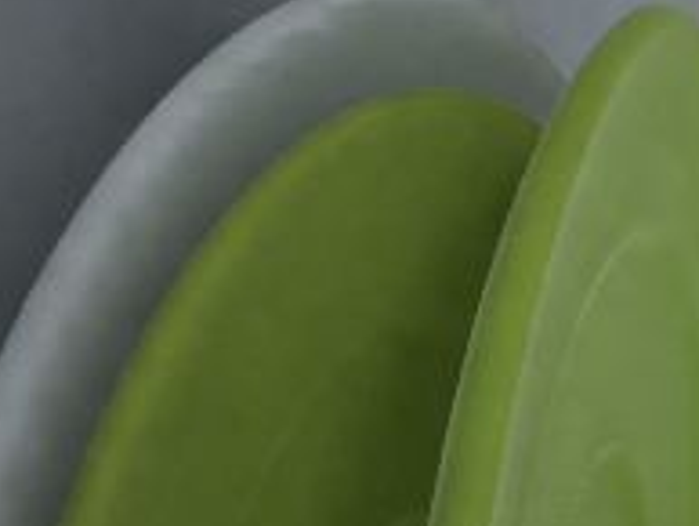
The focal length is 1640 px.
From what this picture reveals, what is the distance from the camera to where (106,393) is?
127 millimetres

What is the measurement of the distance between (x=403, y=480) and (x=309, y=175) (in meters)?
0.04

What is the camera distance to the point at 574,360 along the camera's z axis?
0.460ft

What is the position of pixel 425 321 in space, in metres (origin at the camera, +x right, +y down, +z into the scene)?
(0.007, 0.006, 0.161)

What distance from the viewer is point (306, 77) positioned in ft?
0.47

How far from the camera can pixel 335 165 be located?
13.9cm

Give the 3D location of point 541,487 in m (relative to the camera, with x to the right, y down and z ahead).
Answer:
(0.016, 0.018, 0.134)

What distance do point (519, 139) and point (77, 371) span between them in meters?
0.07

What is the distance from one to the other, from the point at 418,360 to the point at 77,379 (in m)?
0.05

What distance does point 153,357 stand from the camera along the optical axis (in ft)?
0.39

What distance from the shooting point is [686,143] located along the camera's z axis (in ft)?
0.55

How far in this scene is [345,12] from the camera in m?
0.14

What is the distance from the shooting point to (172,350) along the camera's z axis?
120mm

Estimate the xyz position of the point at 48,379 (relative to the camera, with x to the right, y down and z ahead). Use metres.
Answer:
(-0.021, 0.008, 0.114)

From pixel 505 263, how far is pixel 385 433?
49mm

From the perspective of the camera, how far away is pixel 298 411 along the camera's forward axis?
14.1cm
